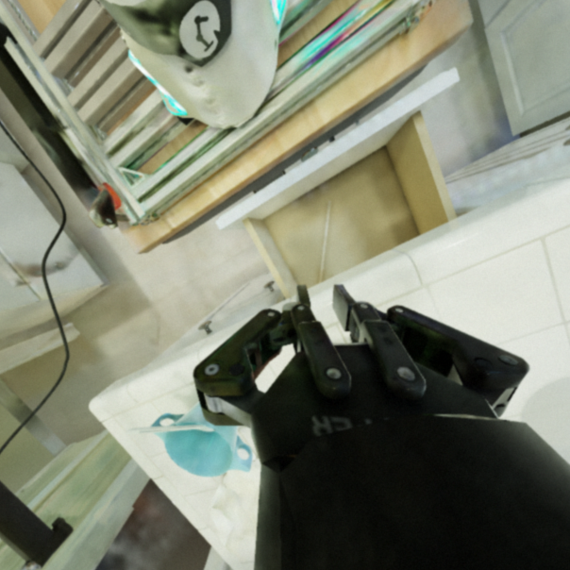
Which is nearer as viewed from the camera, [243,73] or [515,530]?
[515,530]

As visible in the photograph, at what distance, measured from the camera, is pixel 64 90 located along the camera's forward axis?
0.312 m

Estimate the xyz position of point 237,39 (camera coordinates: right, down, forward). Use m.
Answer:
(-0.044, -0.224, 0.195)

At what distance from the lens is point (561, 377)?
24.2 centimetres

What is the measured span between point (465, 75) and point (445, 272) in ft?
4.043

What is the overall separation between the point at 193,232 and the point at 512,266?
4.254 ft

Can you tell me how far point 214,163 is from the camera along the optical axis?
31.9cm

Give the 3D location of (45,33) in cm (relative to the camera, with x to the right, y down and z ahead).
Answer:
(-32.8, -34.2, 29.1)

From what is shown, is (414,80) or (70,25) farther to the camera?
(414,80)

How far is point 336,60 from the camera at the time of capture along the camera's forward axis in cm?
25.9

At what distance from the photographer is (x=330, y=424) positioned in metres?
0.062

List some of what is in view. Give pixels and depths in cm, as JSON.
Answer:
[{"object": "drawer", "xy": [390, 151], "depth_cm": 36.2}]

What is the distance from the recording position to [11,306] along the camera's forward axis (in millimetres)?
882

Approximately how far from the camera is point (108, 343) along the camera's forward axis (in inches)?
59.92

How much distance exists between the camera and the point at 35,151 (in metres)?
1.212

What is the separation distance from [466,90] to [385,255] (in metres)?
1.198

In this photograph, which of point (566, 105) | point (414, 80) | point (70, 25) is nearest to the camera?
point (70, 25)

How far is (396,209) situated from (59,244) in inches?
65.51
